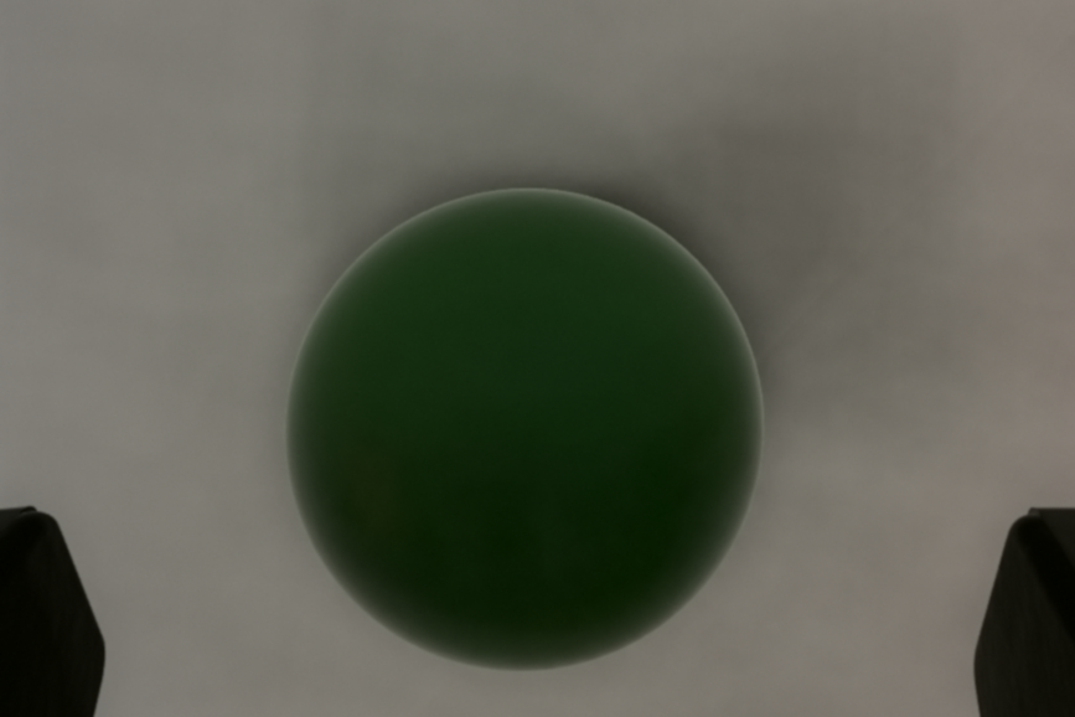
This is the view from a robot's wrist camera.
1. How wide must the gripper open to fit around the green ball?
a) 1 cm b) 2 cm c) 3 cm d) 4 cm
d)
